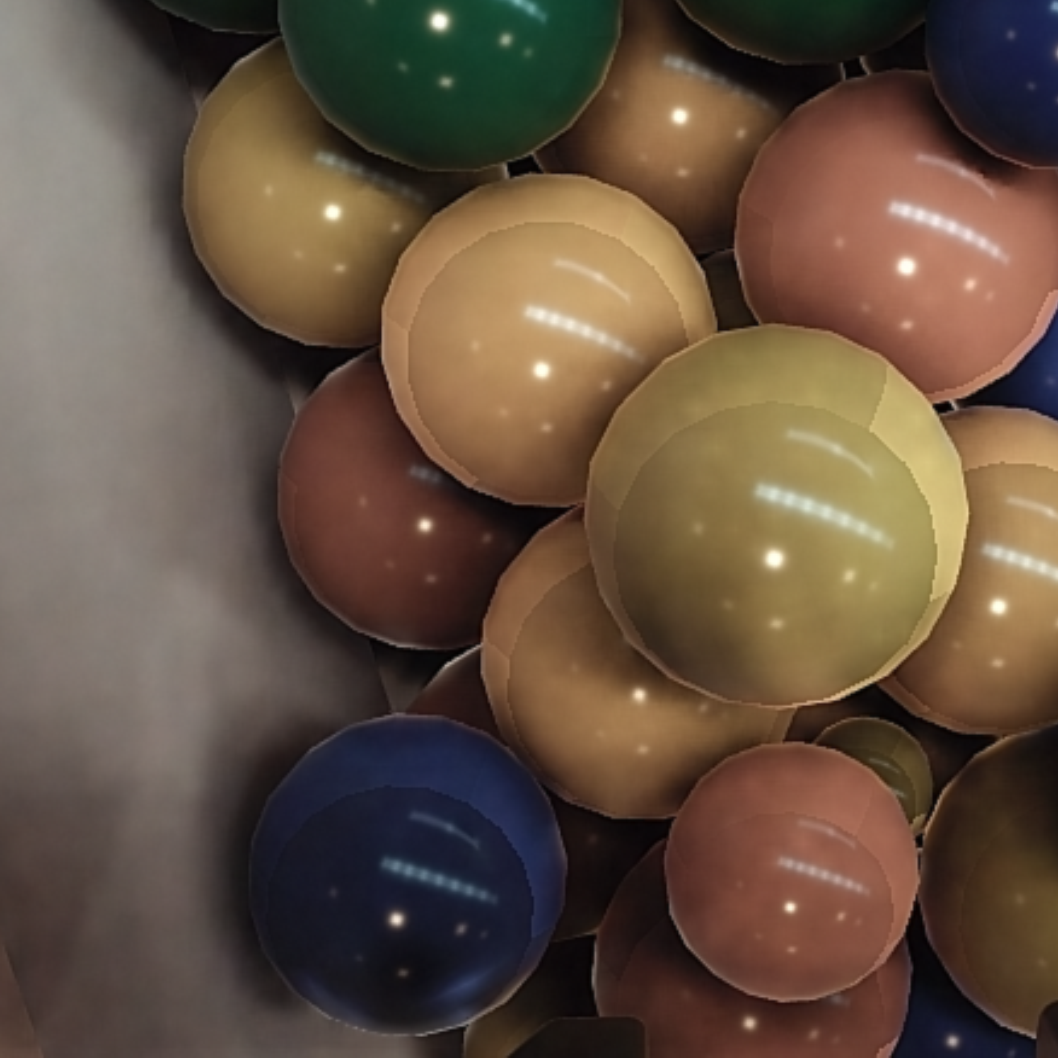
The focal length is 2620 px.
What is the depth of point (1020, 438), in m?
0.134
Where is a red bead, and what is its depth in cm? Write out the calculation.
Pixel: (742, 868)
Edges: (780, 744), (803, 999)
Apparent size = sqrt((803 - 780)^2 + (999 - 744)^2) = 256 px
Physical size ≈ 1.2 cm
Distance from the camera = focal length * physical size / apparent size = 2620 * 1.2 / 256 = 12.3 cm
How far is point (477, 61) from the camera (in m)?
0.125
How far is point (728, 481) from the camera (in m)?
0.118
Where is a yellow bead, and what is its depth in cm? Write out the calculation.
Pixel: (718, 564)
Edges: (641, 384), (910, 653)
Apparent size = sqrt((910 - 641)^2 + (653 - 384)^2) = 380 px
Physical size ≈ 1.8 cm
Distance from the camera = focal length * physical size / apparent size = 2620 * 1.8 / 380 = 12.4 cm
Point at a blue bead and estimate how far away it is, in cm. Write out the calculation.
Pixel: (445, 861)
Edges: (397, 1033), (417, 715)
Apparent size = sqrt((417 - 397)^2 + (1033 - 715)^2) = 319 px
Physical size ≈ 1.6 cm
Distance from the camera = focal length * physical size / apparent size = 2620 * 1.6 / 319 = 13.1 cm
